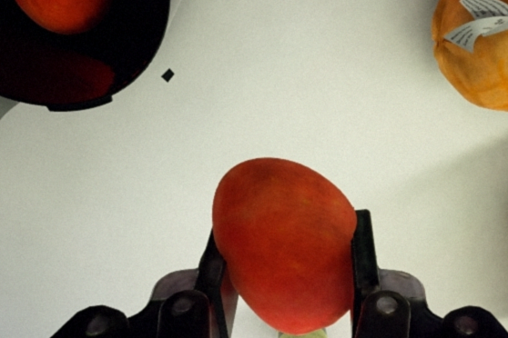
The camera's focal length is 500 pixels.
In reality, the red toy fruit at pixel x=299, y=243 is 38 mm wide.
